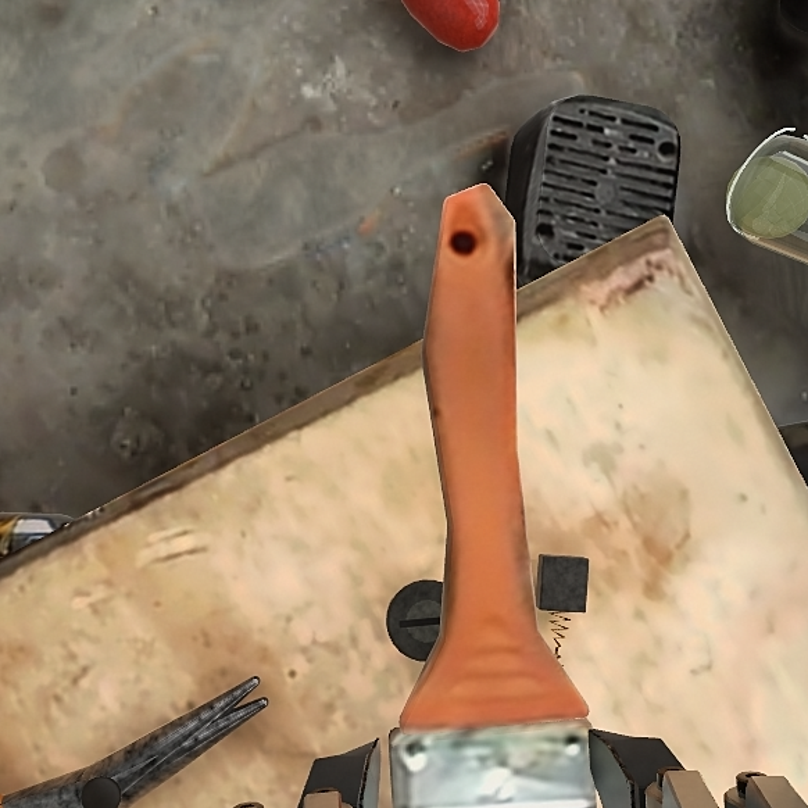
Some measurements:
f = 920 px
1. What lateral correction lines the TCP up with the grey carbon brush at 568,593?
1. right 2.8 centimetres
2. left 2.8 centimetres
1.
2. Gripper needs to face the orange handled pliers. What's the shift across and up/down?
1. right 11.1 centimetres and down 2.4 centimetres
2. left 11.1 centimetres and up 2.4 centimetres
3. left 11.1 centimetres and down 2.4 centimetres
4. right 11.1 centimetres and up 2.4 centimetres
3.
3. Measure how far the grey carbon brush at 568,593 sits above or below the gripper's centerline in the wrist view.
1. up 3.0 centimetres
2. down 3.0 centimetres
1.
